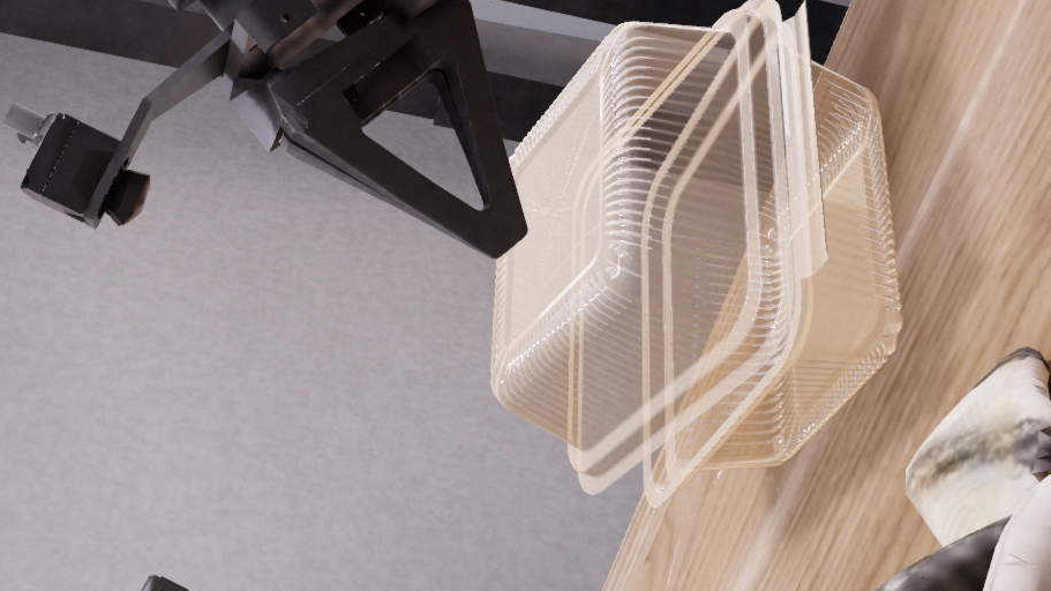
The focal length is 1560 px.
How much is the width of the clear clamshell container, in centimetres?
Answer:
12.5
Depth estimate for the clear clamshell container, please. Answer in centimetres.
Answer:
42.9
